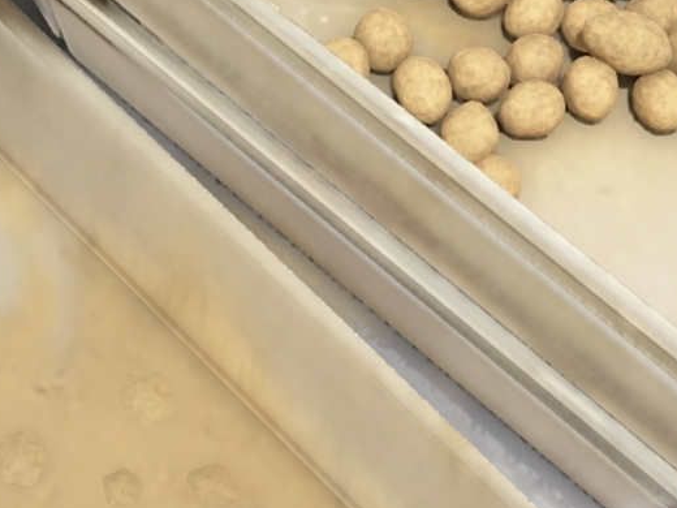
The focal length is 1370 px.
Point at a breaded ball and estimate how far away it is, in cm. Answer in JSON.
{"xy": [650, 44], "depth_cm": 63.9}
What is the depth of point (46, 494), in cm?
62.3
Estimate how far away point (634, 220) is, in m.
0.641
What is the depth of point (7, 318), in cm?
66.1
